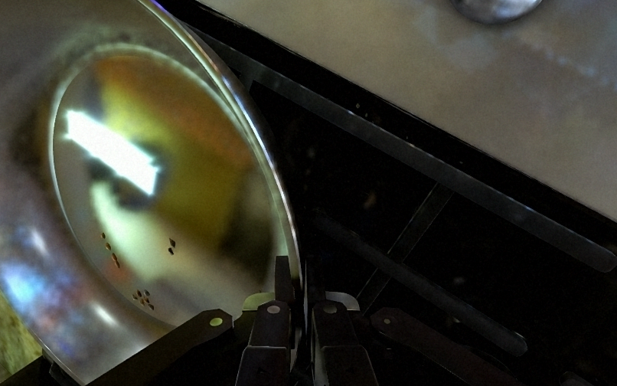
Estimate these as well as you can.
Question: What depth does the camera see the surface at x=303, y=214 at in inches? Format: JSON
Answer: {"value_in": 10.6}

Question: How far does the camera sit from the stove grate at x=466, y=313 in inches? Format: JSON
Answer: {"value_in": 7.7}

Question: Which one is more in the foreground, the surface at x=328, y=53 or the surface at x=145, y=201? Format: JSON
Answer: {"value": "surface at x=328, y=53"}

Question: camera to the surface at x=474, y=315 distance pls
In inches, please. Format: JSON
Answer: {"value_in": 7.6}

Question: Tell me the distance between the camera and the surface at x=311, y=215. In inches, please. Format: JSON
Answer: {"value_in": 8.4}

Question: What distance separates the surface at x=556, y=341 from the camera in inches? Format: JSON
Answer: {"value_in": 8.9}

